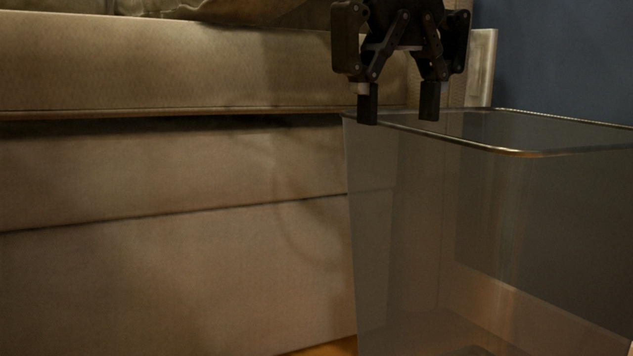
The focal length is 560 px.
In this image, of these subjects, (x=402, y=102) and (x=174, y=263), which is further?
(x=402, y=102)

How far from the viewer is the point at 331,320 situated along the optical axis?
0.79 metres

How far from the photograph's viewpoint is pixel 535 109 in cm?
77.3

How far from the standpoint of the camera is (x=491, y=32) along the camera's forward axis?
2.658ft

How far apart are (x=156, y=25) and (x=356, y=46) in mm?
258

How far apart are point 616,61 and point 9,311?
742mm

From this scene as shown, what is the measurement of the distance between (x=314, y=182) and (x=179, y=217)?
182 millimetres

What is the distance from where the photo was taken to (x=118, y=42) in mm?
569

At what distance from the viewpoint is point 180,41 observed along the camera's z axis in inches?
23.71

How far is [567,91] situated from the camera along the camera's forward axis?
72.9 cm

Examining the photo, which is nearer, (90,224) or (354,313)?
(90,224)

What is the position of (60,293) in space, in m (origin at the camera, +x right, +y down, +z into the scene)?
(-0.277, 0.125, 0.601)

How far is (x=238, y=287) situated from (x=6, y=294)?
0.846 ft

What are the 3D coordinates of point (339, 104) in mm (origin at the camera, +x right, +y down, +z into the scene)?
(29, -95, 714)

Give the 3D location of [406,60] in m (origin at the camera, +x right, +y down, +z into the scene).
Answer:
(0.126, -0.163, 0.774)

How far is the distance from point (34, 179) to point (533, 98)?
2.081ft

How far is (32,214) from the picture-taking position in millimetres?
570

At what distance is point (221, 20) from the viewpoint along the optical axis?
70.3cm

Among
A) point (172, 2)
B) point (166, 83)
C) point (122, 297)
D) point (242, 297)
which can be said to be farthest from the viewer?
point (172, 2)

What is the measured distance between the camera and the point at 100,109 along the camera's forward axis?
56.6 centimetres

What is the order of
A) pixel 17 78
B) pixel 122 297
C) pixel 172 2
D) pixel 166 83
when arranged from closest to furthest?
pixel 17 78 < pixel 166 83 < pixel 122 297 < pixel 172 2

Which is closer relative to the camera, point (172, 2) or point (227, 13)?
point (227, 13)

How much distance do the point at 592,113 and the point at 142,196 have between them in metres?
0.56
